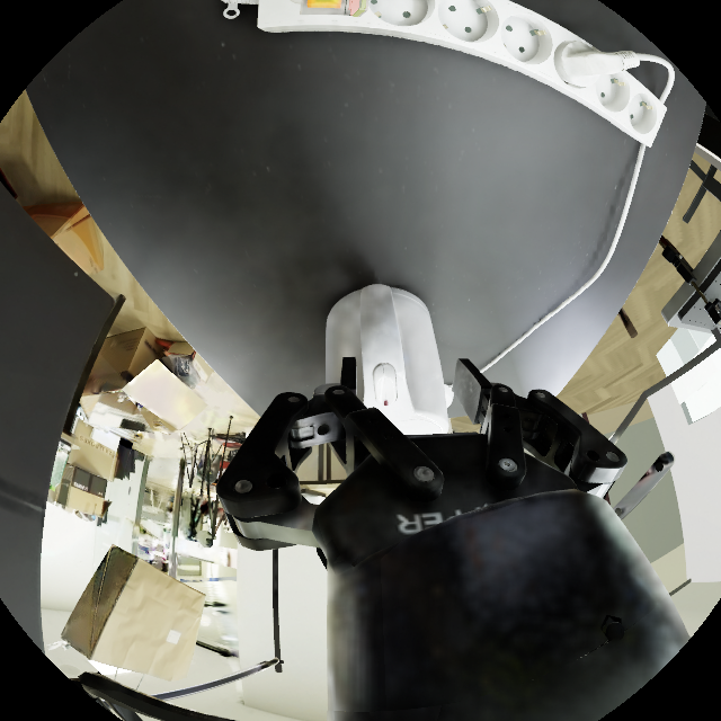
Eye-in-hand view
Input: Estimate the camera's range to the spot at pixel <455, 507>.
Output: Approx. 69 mm.
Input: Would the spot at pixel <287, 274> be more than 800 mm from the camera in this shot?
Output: No.
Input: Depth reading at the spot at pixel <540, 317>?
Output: Approx. 377 mm.
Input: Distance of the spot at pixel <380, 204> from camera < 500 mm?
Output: Yes.
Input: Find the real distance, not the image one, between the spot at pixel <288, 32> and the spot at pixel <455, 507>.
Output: Approx. 282 mm.
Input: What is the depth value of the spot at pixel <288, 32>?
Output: Approx. 111 mm.
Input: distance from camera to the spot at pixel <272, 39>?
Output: Approx. 115 mm.
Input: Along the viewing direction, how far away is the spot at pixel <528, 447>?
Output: Approx. 122 mm.
